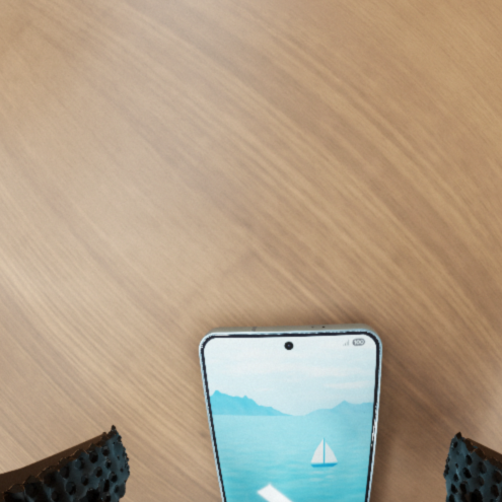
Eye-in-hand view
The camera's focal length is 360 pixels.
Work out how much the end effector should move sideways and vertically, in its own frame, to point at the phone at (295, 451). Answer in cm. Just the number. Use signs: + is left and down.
[-0.4, +3.7]
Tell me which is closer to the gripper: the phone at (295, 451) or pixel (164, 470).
phone at (295, 451)
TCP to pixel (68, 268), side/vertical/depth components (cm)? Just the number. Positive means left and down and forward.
[+9.6, -3.8, +6.2]
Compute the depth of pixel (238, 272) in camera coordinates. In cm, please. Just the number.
13.8
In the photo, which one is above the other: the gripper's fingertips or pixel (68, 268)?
pixel (68, 268)
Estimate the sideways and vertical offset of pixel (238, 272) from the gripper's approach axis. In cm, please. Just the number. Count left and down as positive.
[+1.9, -3.7]
